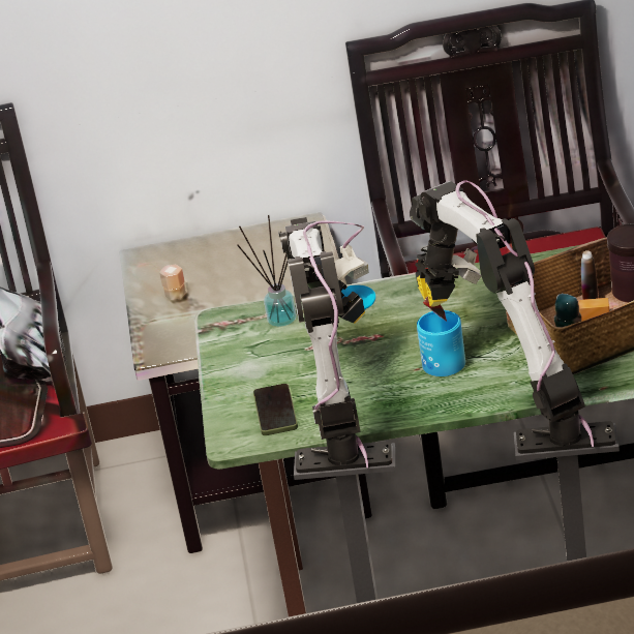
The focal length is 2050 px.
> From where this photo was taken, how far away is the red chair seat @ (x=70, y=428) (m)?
Maybe 4.95m.
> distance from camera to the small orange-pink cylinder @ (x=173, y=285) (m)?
The small orange-pink cylinder @ (x=173, y=285) sits about 5.14m away.
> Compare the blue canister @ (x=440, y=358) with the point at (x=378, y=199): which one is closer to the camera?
The blue canister @ (x=440, y=358), it seems.
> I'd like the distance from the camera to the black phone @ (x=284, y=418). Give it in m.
Roughly 4.41m from the viewpoint.
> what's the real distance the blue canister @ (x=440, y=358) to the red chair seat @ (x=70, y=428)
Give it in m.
Approximately 1.01m.
